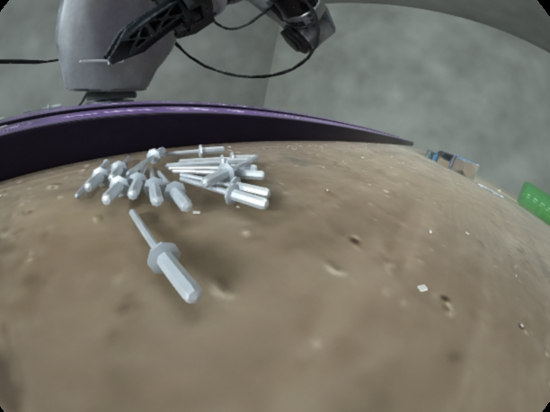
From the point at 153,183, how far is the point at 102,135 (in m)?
0.060

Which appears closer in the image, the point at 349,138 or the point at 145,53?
the point at 145,53

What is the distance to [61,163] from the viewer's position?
0.258 ft

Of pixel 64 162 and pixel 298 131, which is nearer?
pixel 64 162

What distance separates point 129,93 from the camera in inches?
10.67

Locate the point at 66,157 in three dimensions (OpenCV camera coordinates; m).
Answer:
(-0.102, -0.024, 0.080)

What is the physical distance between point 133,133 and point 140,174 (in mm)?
54

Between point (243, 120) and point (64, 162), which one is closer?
point (64, 162)

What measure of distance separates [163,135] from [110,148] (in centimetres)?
3.2

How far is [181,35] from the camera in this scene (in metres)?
0.172

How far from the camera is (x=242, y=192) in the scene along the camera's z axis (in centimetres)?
7.4

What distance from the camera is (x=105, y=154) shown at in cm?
9.7

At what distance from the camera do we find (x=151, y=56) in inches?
9.58

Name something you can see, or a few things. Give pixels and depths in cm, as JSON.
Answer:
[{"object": "long purple beam", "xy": [77, 128], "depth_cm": 7.9}, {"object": "green bottle", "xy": [528, 197], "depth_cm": 31.0}]

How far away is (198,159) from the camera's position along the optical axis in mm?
108

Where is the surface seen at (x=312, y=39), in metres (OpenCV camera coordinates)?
(0.058, -0.258, 0.292)

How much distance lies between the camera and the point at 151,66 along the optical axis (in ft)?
0.841

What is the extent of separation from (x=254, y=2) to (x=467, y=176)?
61.4 cm
